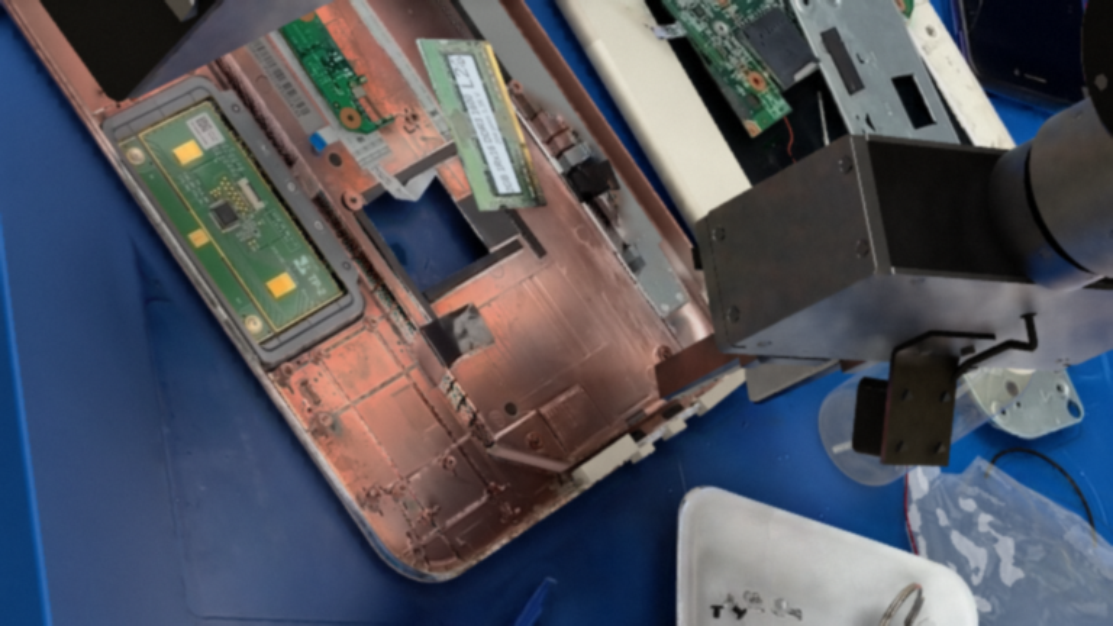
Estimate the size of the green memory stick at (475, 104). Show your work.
Real span ≈ 6.7 cm
Edge pixels: (451, 39), (513, 208)
Apparent span = √((513 − 451)² + (208 − 39)²) = 180 px
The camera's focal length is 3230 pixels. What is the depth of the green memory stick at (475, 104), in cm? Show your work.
Distance from the camera = focal length × real span ÷ apparent span = 3230 × 6.7 ÷ 180 = 120.2 cm
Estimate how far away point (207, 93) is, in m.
1.08
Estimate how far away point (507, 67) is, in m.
1.16
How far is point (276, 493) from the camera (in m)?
1.03
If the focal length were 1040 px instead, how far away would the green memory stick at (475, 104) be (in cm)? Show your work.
Distance from the camera = focal length × real span ÷ apparent span = 1040 × 6.7 ÷ 180 = 38.7 cm
